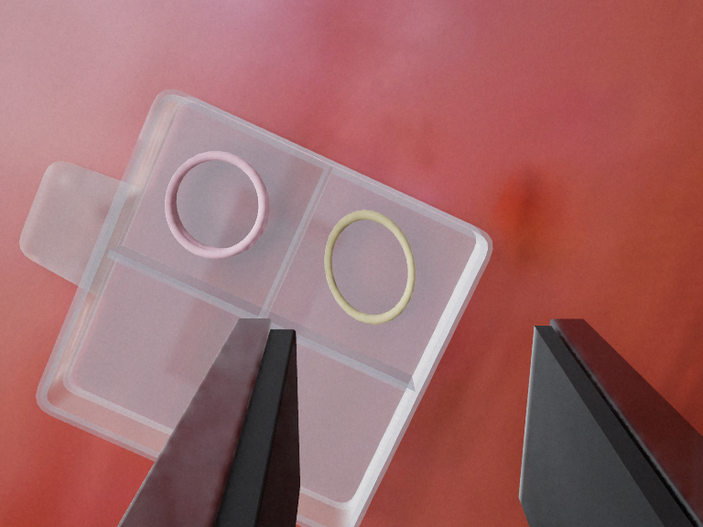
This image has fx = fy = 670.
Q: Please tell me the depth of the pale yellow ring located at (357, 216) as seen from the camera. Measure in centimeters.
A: The camera sees the pale yellow ring located at (357, 216) at a depth of 13.1 cm.
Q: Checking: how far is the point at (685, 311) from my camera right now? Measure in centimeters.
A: The point at (685, 311) has a depth from the camera of 13.6 cm.
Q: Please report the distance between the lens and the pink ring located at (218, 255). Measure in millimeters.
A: The estimated depth of the pink ring located at (218, 255) from the camera is 131 mm.
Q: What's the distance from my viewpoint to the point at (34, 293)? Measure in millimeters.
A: The z-distance from the camera to the point at (34, 293) is 140 mm.
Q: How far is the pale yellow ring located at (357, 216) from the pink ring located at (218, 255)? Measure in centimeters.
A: A string stretched from the pale yellow ring located at (357, 216) to the pink ring located at (218, 255) would measure 2.8 cm.
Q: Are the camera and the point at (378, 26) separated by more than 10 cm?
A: yes
